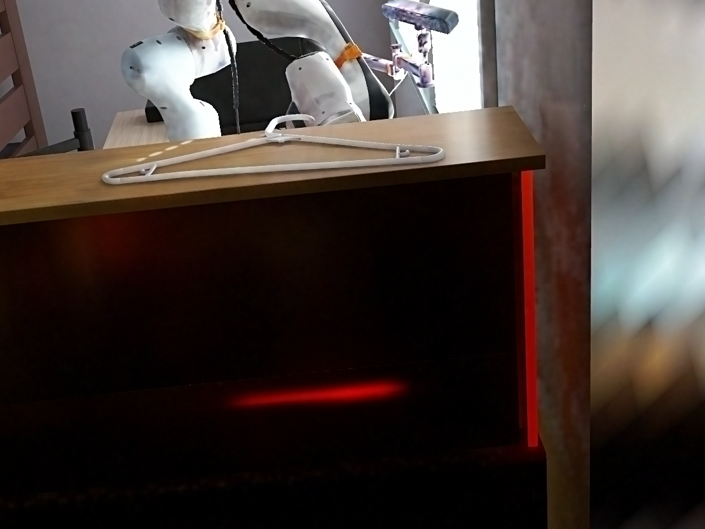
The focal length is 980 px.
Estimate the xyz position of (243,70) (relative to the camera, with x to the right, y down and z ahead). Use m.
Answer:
(-0.299, -0.532, 2.664)

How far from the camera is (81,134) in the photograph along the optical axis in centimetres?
236.0

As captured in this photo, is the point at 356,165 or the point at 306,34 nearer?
the point at 356,165

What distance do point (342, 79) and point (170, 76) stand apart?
0.528 m

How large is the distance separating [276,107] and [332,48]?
3.617ft

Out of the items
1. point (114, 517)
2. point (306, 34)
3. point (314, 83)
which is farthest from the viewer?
point (306, 34)

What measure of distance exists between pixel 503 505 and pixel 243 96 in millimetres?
1645

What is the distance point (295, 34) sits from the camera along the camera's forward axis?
1661mm

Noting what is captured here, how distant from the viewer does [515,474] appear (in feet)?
4.413

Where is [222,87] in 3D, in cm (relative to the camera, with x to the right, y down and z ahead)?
(-35.8, -48.8, 268.4)

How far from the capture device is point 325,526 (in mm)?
1367

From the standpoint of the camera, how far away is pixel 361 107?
161.9 centimetres

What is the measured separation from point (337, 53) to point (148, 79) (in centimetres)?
46.4

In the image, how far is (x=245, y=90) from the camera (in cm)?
269.8

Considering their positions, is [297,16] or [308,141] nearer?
[308,141]

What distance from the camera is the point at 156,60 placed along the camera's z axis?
6.292 ft

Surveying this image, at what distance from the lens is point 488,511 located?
1.369m

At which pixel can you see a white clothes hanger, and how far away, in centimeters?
[426, 149], 116.7 centimeters
